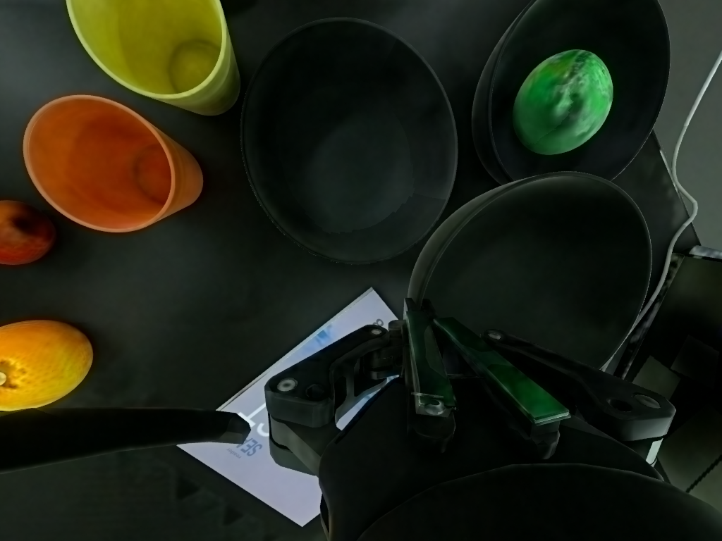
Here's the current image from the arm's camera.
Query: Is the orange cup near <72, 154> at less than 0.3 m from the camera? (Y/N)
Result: Y
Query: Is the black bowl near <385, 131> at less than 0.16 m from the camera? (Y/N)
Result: N
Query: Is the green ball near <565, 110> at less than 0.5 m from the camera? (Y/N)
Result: Y
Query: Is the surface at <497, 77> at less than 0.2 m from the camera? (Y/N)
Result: N
